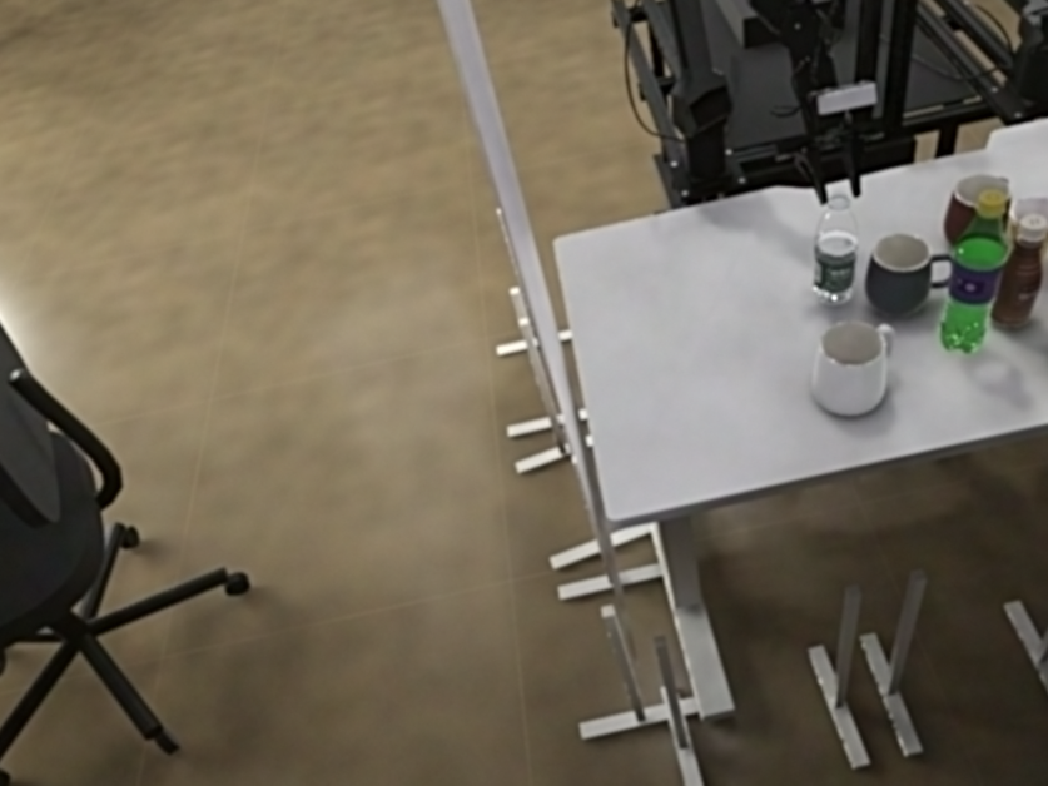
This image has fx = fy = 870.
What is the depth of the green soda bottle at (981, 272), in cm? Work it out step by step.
Real span: about 5.9 cm
Edges: (951, 266), (1000, 276)
Span in pixels = sqrt((1000 - 951)^2 + (276 - 266)^2) = 50 px
Depth = focal length * real span / span in pixels = 870 * 5.9 / 50 = 102.7 cm
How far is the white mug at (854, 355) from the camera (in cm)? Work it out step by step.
Real span: about 12.1 cm
Edges: (842, 413), (861, 323)
Span in pixels = sqrt((861 - 842)^2 + (413 - 323)^2) = 92 px
Depth = focal length * real span / span in pixels = 870 * 12.1 / 92 = 114.4 cm
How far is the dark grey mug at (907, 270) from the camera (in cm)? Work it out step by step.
Real span: about 11.2 cm
Edges: (899, 315), (915, 236)
Span in pixels = sqrt((915 - 899)^2 + (315 - 236)^2) = 81 px
Depth = focal length * real span / span in pixels = 870 * 11.2 / 81 = 120.3 cm
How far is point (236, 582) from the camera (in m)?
1.987
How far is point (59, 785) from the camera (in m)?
1.787
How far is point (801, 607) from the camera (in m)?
1.801
